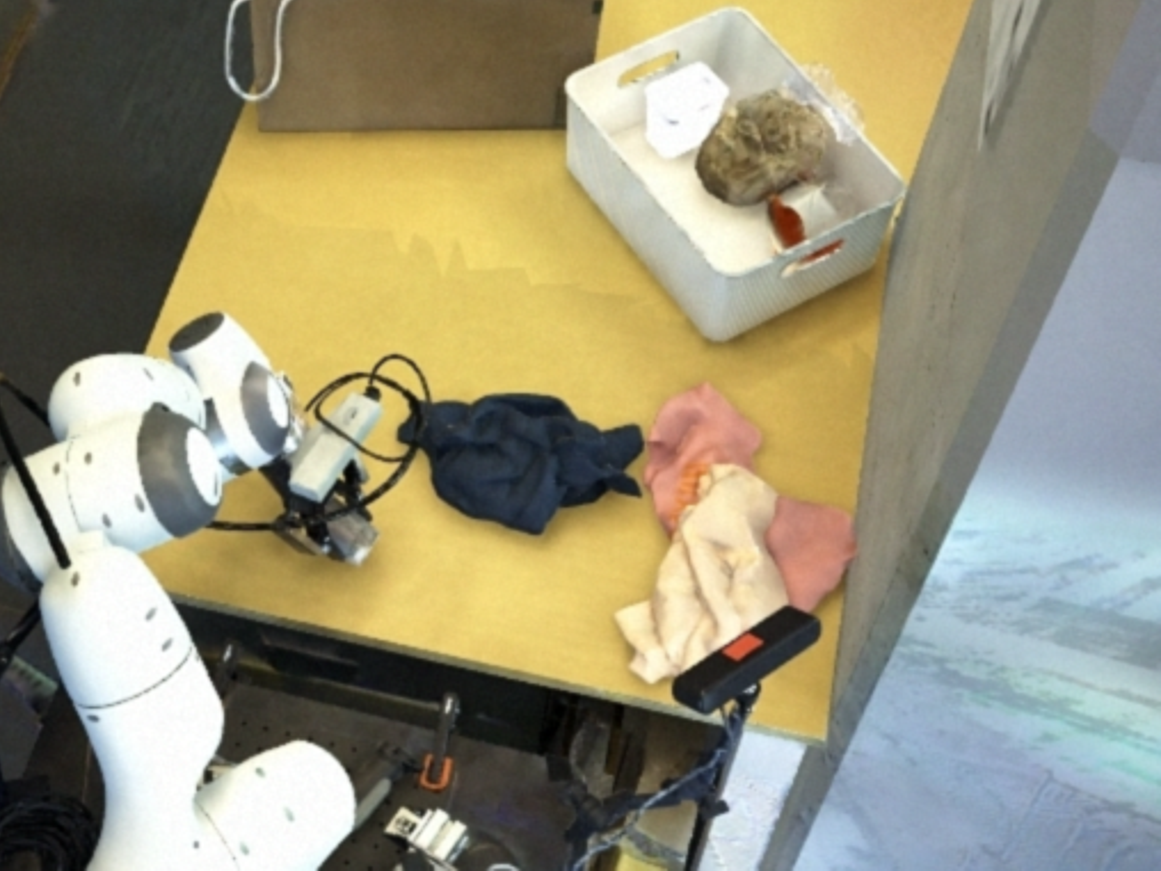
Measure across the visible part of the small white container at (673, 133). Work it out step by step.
True size: about 12.1 cm
Opposite edges: (646, 128), (726, 88)
Apparent size = sqrt((726 - 646)^2 + (128 - 88)^2) = 89 px
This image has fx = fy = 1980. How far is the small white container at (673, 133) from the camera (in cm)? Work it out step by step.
Distance = focal length * true size / apparent size = 1980 * 12.1 / 89 = 269.2 cm
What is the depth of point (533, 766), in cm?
220.3
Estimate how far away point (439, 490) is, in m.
2.377
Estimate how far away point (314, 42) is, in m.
2.604
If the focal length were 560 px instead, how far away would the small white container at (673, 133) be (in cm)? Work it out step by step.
Distance = focal length * true size / apparent size = 560 * 12.1 / 89 = 76.1 cm
